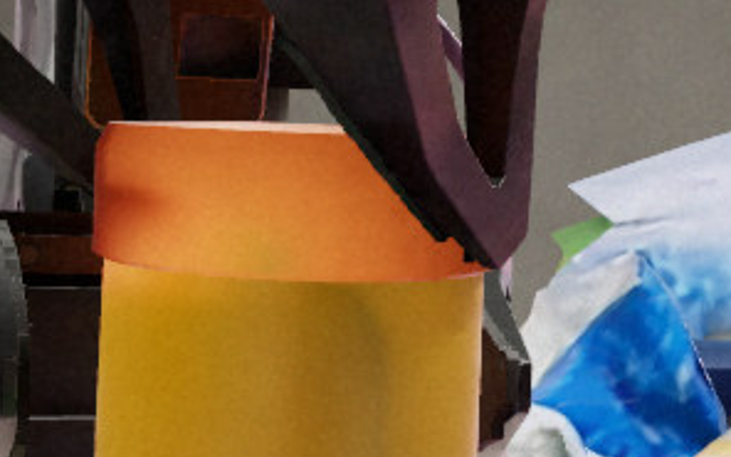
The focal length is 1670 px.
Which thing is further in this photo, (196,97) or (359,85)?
(196,97)

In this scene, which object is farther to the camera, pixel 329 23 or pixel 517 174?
pixel 517 174

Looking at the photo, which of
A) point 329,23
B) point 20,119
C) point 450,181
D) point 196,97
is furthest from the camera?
point 196,97

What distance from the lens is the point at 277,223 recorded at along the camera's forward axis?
258 mm

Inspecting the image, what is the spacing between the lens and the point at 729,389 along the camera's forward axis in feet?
5.41

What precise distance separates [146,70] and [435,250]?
7.5 centimetres

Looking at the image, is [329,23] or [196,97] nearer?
[329,23]

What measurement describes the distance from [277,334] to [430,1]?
6.5 cm

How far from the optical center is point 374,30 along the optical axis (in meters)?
0.21

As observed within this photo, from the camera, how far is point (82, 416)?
0.38m

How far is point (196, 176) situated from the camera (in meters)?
0.26

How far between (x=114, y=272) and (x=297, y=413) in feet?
0.14

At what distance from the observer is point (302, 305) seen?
260 mm

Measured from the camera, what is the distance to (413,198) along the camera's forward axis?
25.6cm

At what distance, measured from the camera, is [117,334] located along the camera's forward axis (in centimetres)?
27.6

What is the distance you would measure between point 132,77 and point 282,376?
0.08 m

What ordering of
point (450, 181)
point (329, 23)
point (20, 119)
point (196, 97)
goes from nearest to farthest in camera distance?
point (329, 23) → point (450, 181) → point (20, 119) → point (196, 97)

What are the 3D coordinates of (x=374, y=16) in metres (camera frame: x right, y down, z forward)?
(0.001, -0.027, 0.211)

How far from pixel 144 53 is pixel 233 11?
0.212 feet

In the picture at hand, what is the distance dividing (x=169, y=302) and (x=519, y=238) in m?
0.06

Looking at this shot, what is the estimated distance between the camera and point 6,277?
0.33m

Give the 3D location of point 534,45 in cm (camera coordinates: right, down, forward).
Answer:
(2.7, -2.9, 26.7)

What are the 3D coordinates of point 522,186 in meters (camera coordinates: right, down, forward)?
(0.026, -0.007, 0.273)
